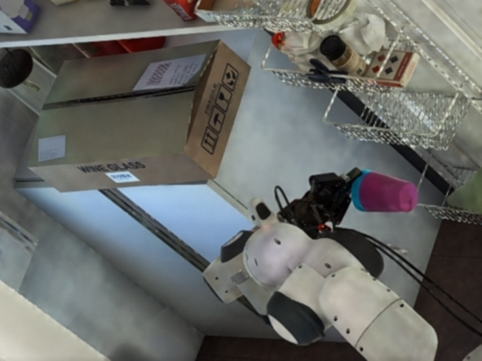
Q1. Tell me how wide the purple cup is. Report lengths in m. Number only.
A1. 0.07

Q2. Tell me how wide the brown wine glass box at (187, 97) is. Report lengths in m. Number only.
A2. 0.31

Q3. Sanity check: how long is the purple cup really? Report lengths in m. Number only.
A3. 0.12

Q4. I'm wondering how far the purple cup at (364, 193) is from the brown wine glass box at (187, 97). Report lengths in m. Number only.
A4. 0.70

